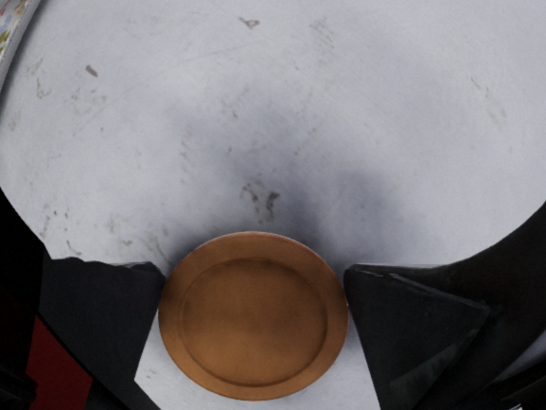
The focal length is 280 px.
Q: Check: the orange brown coaster at <260, 298> nearer than 0.23 meters to camera?
A: Yes
Q: Please report the distance between the lens and the spot at pixel <202, 236>.
A: 0.134 meters
Q: distance camera the spot at pixel <165, 69>
A: 0.127 meters
Q: Say the depth of the spot at pixel <302, 289>.
A: 0.122 meters
